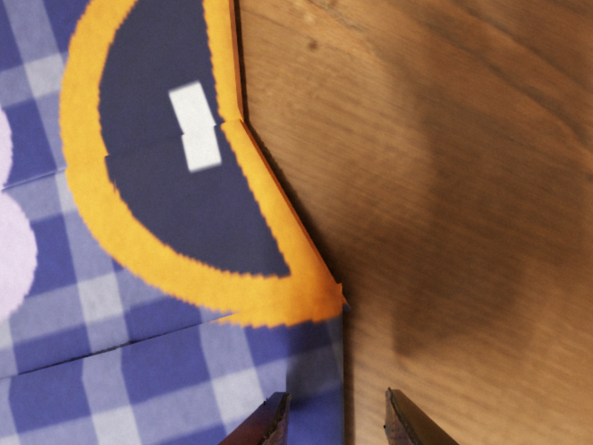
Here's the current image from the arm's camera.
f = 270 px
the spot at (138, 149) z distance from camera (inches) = 4
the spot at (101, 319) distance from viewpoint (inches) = 4
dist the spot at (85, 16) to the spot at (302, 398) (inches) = 6
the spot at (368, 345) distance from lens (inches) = 4
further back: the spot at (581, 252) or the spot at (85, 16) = spot at (85, 16)
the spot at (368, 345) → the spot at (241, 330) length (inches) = 2
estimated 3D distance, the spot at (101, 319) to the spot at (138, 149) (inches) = 2
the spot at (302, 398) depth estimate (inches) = 3
